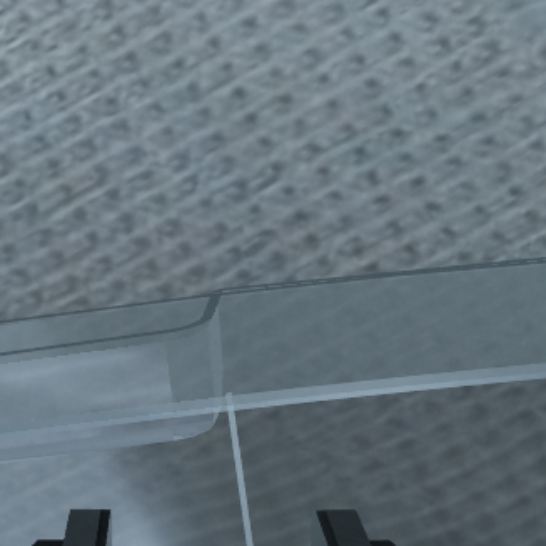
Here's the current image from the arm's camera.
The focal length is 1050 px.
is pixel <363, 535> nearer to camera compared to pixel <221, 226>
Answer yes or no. yes
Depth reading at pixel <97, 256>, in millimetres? about 307 mm
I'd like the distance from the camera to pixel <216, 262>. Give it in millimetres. about 312 mm
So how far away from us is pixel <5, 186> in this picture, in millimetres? about 300 mm
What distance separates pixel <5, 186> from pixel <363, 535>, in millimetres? about 171 mm
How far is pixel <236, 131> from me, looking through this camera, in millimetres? about 302 mm
